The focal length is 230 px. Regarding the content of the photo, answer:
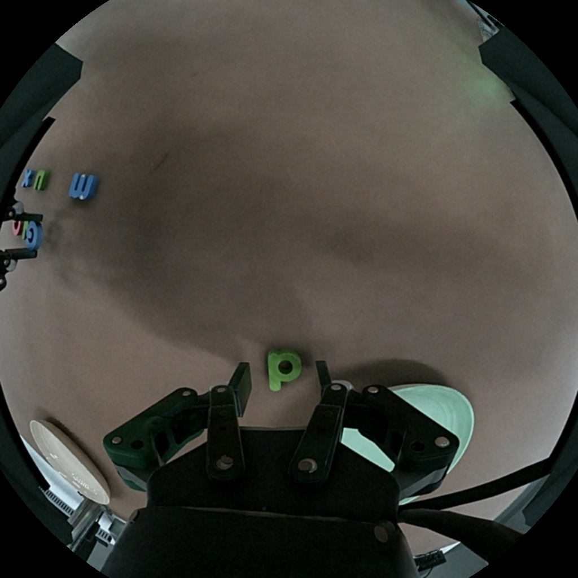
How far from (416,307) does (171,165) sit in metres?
0.224

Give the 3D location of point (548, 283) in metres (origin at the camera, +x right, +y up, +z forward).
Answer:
(0.321, 0.007, 0.161)

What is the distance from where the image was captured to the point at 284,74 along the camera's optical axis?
13.8cm

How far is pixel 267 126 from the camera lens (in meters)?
0.147

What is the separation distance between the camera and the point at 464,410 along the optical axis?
0.157 metres

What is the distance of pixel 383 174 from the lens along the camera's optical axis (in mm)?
152

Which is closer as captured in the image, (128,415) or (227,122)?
(227,122)

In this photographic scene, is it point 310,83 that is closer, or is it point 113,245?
point 310,83

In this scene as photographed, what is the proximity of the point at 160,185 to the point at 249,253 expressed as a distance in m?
0.093

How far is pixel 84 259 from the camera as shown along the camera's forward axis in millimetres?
163

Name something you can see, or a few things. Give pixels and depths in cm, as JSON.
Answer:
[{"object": "green letter", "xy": [276, 357], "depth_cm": 16.4}, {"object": "blue round letter", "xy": [35, 241], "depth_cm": 13.4}, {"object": "white plate", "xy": [76, 449], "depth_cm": 18.9}]

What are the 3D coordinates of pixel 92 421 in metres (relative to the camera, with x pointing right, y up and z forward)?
(-0.254, -0.172, 0.193)

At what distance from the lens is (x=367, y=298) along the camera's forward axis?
166 millimetres

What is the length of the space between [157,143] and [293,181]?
12.2 centimetres

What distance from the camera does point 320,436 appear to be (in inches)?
2.73

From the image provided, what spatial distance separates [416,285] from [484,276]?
0.259ft

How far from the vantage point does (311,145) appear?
149 mm

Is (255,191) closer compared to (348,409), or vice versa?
(348,409)
